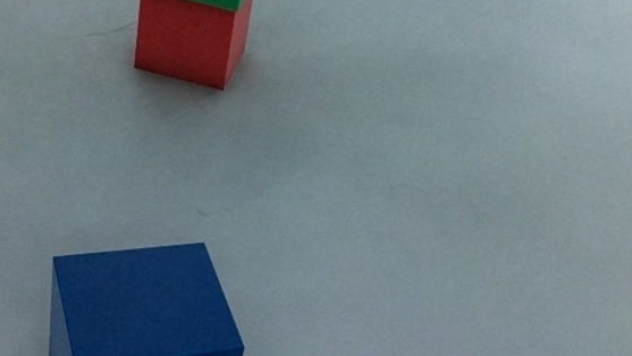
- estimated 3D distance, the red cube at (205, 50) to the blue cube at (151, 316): 0.227 meters
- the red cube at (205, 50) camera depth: 0.485 meters
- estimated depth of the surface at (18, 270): 0.362 meters
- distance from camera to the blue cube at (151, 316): 0.287 meters
